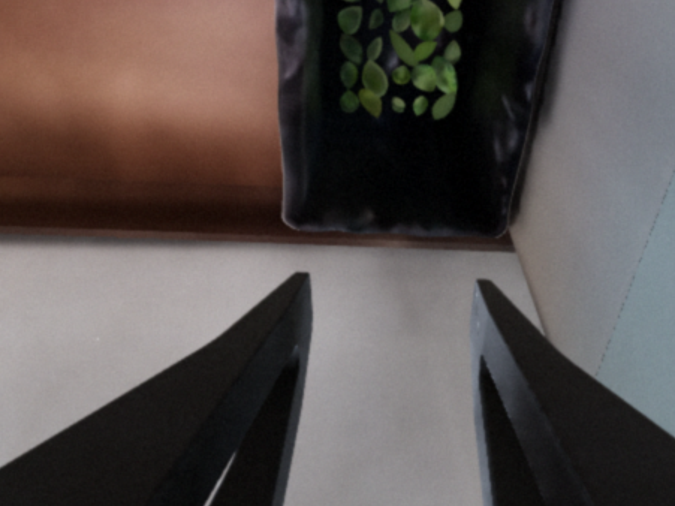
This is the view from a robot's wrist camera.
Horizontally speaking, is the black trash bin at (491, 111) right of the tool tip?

Yes.

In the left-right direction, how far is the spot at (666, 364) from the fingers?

Right: 12.7 cm.

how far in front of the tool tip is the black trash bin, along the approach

~39.2 cm.

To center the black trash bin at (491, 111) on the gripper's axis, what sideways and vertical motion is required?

Right: 7.9 cm and down: 12.0 cm.

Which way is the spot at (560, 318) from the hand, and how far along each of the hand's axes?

Right: 11.6 cm, down: 20.7 cm and forward: 21.8 cm.

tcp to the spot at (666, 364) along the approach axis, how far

~10.4 cm.

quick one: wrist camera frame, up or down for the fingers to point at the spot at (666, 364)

Down.

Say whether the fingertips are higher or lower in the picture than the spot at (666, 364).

Higher.

